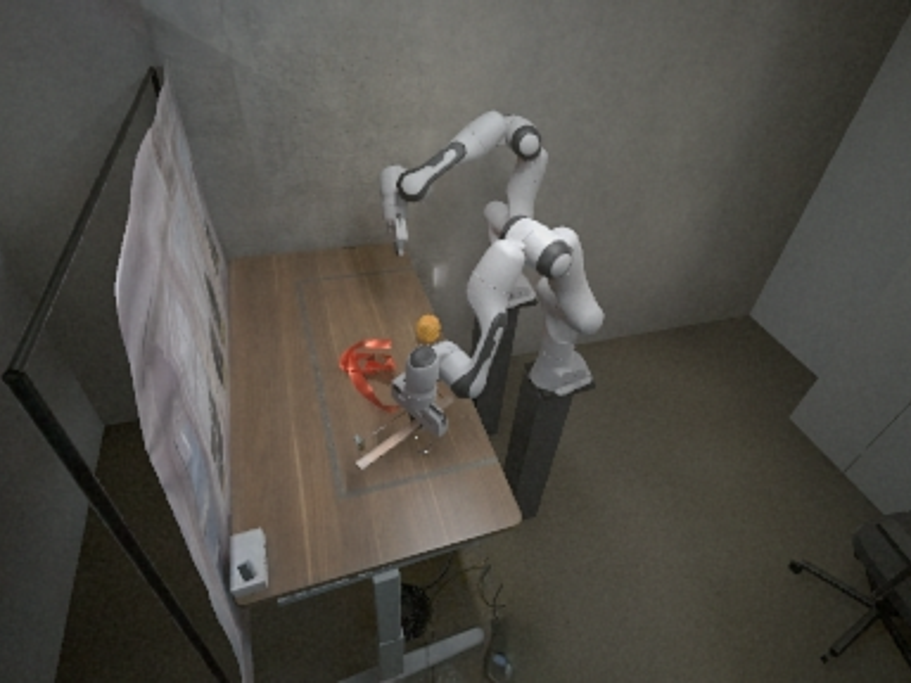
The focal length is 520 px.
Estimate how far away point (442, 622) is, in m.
2.028
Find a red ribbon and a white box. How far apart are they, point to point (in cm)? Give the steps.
Red ribbon: at (364, 345), depth: about 187.4 cm
White box: at (252, 570), depth: about 121.3 cm
Gap across the image: about 53.0 cm
Depth gap = 187.4 - 121.3 = 66.1 cm
Straight-line distance = sqrt(gap across the image^2 + depth gap^2) = sqrt(53.0^2 + 66.1^2) = 84.7 cm
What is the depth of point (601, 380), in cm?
314.7
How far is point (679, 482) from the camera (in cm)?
265.7
